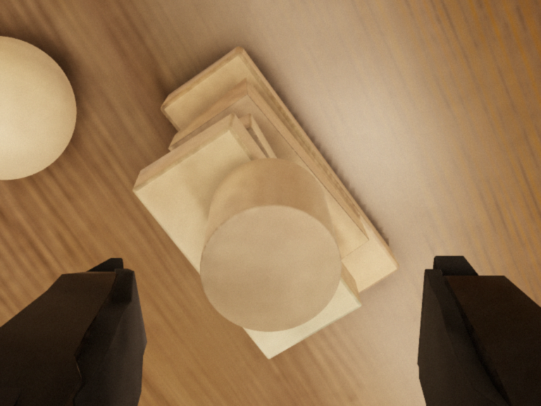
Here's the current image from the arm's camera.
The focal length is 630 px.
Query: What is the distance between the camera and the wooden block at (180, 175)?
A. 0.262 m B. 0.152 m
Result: B. 0.152 m
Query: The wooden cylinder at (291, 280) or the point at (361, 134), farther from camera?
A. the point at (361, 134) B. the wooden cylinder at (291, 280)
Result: A. the point at (361, 134)
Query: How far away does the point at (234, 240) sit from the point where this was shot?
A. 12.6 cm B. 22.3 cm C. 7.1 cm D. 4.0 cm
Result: A. 12.6 cm
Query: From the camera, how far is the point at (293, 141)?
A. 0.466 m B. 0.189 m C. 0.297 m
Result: B. 0.189 m
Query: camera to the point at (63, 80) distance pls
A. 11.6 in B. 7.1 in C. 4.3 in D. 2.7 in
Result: B. 7.1 in
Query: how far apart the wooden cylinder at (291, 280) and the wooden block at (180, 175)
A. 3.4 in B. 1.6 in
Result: B. 1.6 in
